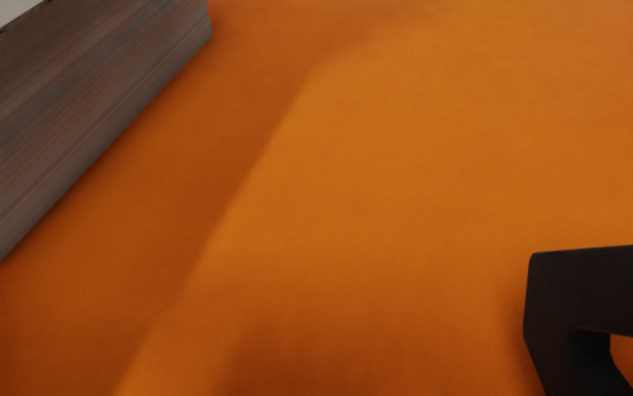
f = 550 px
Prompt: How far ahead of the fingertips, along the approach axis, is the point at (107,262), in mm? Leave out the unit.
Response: 23

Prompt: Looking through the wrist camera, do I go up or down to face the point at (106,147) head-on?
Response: up

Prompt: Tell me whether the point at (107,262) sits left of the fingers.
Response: Yep.

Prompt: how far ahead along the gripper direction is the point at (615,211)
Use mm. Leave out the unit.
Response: 38

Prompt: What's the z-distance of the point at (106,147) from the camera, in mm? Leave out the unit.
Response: 135

